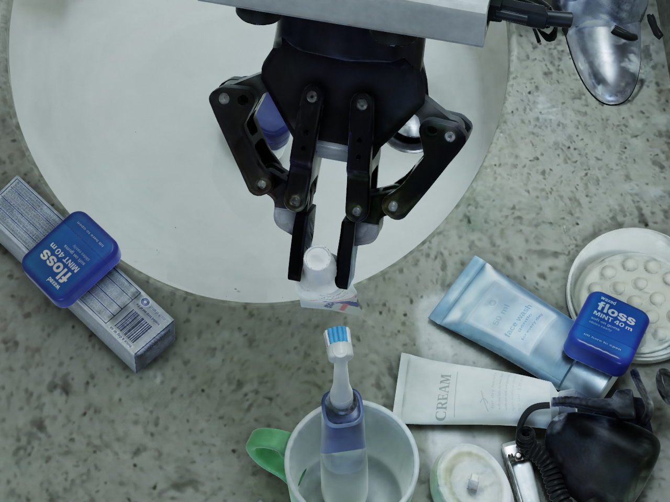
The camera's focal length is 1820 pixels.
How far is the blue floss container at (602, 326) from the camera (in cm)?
110.8
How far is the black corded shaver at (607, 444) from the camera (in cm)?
113.8
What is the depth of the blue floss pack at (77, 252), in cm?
113.0
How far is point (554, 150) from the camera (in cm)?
121.5
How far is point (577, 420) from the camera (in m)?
1.093
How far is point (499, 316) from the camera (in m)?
1.144
